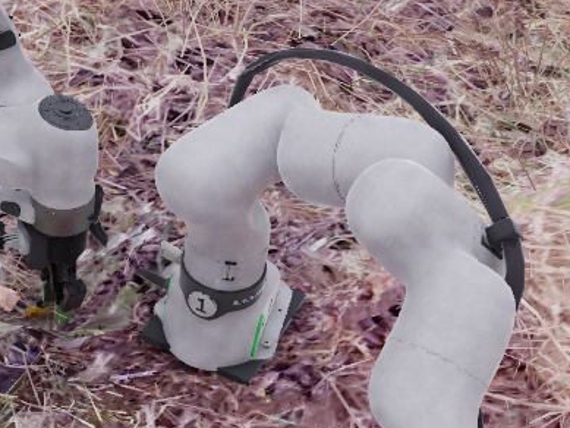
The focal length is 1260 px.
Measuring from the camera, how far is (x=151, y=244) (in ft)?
6.352

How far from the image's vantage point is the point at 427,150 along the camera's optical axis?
137.3 cm

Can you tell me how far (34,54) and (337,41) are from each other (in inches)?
22.29

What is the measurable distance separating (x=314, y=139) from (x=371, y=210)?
19.7cm

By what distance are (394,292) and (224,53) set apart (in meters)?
0.639

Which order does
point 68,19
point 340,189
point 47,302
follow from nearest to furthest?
point 340,189
point 47,302
point 68,19

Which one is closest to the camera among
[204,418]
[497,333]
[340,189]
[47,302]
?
[497,333]

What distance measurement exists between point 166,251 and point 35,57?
0.603 meters

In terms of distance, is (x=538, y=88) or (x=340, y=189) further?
(x=538, y=88)

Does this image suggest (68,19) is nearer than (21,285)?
No

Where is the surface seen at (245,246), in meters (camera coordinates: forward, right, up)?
(1.621, -0.051, -0.042)

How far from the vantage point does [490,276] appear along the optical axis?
125.9 centimetres

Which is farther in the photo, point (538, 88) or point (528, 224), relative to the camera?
point (538, 88)

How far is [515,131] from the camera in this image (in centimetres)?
225.1

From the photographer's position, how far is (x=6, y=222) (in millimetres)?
1924

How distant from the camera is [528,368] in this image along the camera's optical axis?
5.826 ft

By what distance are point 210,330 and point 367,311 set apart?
0.898 ft

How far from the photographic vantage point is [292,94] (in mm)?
1582

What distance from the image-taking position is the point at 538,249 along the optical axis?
1966 millimetres

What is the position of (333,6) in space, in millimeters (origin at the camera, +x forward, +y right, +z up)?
(2477, 93, 404)

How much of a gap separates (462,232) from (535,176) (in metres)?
0.886

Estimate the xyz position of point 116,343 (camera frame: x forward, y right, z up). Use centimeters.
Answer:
(176.8, -23.8, -18.3)

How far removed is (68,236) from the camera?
5.445ft
